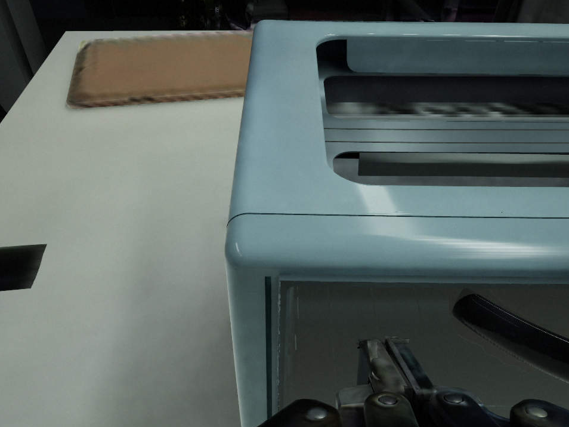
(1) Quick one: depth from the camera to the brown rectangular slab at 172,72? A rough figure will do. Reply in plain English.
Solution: It's roughly 0.67 m from the lens.
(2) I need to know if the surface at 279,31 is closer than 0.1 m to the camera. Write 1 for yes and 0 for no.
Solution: 0
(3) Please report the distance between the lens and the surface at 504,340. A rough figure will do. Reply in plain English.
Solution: It's about 0.15 m away.
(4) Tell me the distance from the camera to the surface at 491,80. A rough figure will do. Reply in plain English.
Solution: Somewhere near 0.29 m.
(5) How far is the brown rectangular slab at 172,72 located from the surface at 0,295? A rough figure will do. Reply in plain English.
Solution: They're about 0.39 m apart.
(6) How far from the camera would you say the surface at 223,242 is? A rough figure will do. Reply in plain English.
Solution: 0.44 m, roughly.
